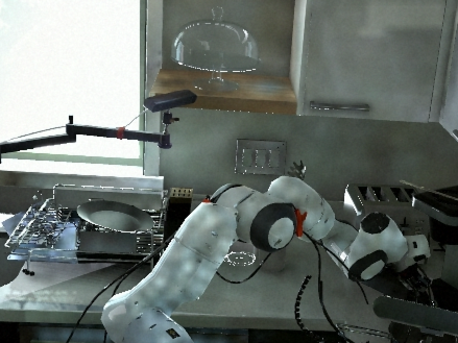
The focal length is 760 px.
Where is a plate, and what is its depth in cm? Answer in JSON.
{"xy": [96, 215], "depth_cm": 227.0}
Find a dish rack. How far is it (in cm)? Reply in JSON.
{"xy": [94, 243], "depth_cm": 216.7}
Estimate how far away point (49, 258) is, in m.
2.200
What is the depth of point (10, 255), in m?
2.190
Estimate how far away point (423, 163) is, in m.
2.656
